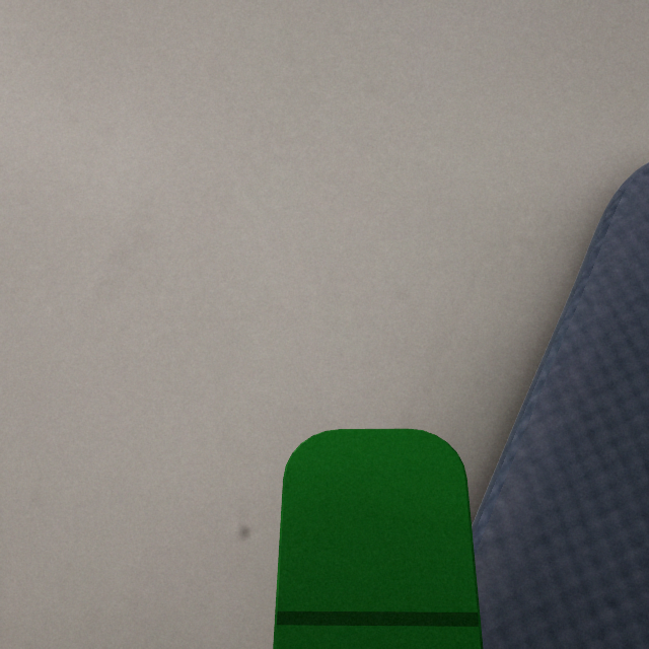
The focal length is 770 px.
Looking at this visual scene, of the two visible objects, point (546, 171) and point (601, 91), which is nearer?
point (546, 171)

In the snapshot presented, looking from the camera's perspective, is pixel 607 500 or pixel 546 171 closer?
pixel 607 500

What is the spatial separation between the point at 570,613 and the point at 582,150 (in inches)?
7.37

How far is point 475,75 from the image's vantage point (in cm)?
33.7

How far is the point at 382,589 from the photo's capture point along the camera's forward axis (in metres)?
0.113

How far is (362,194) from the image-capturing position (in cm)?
30.6

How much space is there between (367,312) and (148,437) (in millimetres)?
87

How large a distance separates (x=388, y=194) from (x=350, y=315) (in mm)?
59

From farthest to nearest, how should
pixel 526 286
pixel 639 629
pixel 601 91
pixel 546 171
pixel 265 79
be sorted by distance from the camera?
pixel 265 79
pixel 601 91
pixel 546 171
pixel 526 286
pixel 639 629

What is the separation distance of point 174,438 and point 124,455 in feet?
0.057

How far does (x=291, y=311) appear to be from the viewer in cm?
27.9

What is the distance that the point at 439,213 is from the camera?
11.71 inches

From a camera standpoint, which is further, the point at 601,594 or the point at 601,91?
the point at 601,91

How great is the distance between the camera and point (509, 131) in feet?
1.042

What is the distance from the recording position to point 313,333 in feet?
0.895

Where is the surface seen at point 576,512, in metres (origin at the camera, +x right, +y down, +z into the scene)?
(0.068, 0.051, 0.208)

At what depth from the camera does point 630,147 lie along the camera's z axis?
1.009 feet

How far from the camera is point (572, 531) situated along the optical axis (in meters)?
0.205

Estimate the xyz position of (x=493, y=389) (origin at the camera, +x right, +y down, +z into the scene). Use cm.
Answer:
(5.6, 2.2, 25.5)

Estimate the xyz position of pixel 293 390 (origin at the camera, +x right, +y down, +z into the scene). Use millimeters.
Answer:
(-10, 23, 261)

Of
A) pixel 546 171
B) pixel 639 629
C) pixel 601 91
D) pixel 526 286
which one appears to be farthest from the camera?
pixel 601 91

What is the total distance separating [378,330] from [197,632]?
114mm

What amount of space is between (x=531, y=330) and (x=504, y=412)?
0.034 meters
